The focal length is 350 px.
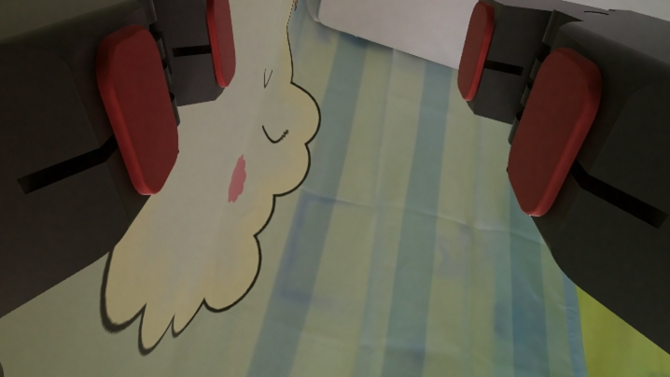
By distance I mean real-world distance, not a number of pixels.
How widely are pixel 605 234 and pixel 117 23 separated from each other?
10.0 centimetres

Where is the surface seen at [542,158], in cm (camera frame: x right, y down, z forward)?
(4.4, -0.7, 7.5)

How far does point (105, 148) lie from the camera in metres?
0.07

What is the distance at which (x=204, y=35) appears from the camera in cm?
12.2

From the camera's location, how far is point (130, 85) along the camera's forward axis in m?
0.07

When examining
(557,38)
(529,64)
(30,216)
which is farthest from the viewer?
(529,64)

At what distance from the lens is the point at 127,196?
0.07 metres

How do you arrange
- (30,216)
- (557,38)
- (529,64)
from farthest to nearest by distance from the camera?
(529,64), (557,38), (30,216)

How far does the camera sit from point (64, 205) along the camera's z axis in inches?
2.44

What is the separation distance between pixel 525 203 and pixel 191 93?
0.12 m

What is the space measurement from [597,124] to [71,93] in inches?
3.48

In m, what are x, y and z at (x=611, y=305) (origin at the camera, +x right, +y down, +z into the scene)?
(0.051, 0.022, 0.065)

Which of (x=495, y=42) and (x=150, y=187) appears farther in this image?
(x=495, y=42)

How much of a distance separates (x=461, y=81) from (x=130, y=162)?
127 millimetres

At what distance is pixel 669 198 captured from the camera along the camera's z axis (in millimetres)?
53

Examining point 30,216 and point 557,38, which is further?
point 557,38

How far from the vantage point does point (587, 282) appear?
0.07 m

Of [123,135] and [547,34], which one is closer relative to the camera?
[123,135]

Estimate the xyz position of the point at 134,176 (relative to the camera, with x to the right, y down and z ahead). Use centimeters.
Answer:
(-4.2, -0.2, 7.4)

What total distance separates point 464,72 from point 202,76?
103 millimetres

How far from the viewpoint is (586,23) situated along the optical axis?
8.0cm

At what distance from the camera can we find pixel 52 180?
0.06 metres
